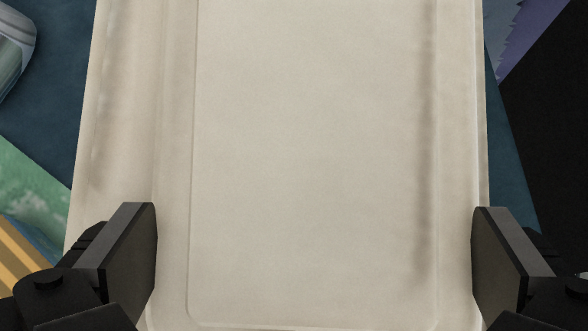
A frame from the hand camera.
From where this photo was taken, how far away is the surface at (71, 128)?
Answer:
Approximately 28.8 cm
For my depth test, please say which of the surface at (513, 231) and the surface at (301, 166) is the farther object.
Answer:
The surface at (301, 166)
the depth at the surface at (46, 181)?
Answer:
Approximately 27.9 cm
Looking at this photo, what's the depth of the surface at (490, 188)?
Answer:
Approximately 28.1 cm
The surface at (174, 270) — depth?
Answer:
Approximately 15.3 cm
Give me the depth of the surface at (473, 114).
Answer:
Approximately 16.5 cm
